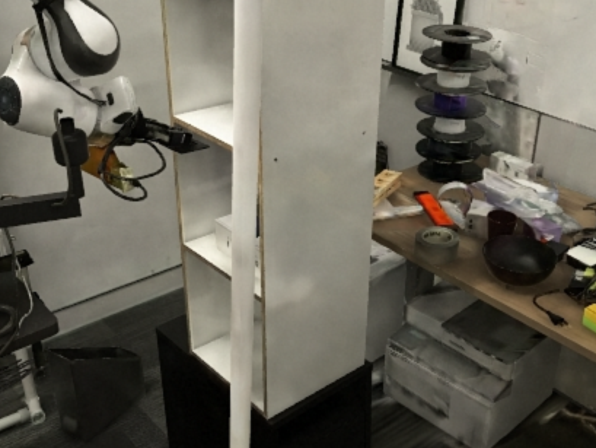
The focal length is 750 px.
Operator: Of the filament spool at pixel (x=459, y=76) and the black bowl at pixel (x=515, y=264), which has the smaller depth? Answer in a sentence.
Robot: It's the black bowl.
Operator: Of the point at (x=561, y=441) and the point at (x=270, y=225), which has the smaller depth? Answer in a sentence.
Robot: It's the point at (x=270, y=225).
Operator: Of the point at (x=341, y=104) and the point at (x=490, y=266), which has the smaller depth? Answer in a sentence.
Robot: It's the point at (x=341, y=104).
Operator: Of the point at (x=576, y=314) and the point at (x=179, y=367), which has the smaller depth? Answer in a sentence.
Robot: It's the point at (x=576, y=314).
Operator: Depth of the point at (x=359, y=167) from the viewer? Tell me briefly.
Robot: 1.53 metres or so.
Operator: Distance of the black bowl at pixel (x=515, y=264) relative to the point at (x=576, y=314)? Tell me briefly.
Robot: ~0.22 metres
